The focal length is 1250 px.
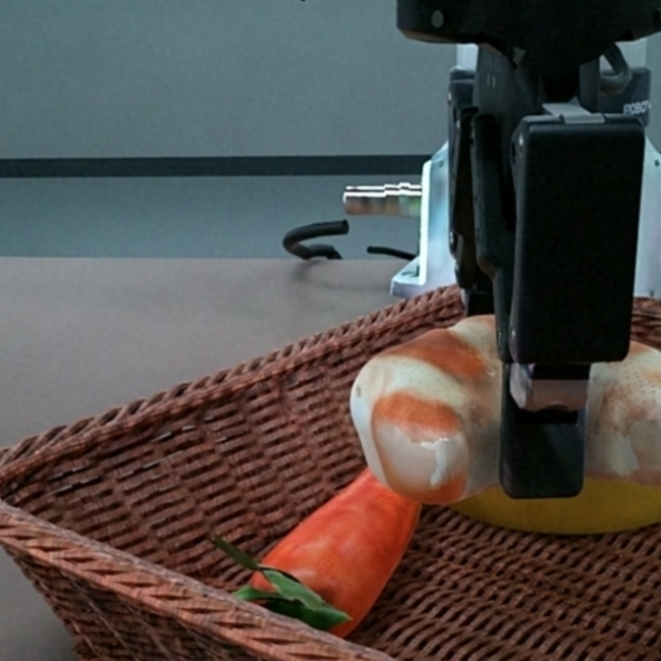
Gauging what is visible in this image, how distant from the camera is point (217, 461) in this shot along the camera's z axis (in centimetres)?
46.5

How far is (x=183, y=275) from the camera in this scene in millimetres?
960

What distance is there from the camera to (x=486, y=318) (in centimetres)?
37.4

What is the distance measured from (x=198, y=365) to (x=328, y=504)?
0.31 metres

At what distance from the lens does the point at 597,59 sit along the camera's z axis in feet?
1.02

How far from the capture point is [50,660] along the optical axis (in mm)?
415

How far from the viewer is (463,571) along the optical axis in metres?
0.45

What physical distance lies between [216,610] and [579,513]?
0.675ft

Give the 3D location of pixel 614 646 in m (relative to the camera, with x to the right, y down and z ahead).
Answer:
(0.091, 0.101, 0.399)

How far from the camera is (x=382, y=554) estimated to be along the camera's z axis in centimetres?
41.5

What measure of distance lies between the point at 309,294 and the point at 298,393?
388mm

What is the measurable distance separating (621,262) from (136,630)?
0.17 meters

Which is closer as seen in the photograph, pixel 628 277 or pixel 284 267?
pixel 628 277

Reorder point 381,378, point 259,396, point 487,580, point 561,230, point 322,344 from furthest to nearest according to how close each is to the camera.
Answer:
point 322,344
point 259,396
point 487,580
point 381,378
point 561,230

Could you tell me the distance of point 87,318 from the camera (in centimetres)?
84.3

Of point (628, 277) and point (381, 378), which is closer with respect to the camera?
point (628, 277)

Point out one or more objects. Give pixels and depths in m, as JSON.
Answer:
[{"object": "reddish brown basket", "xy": [171, 635], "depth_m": 0.342}]

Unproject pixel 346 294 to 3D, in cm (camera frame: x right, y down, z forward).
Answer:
(1.2, -2.5, 89.0)
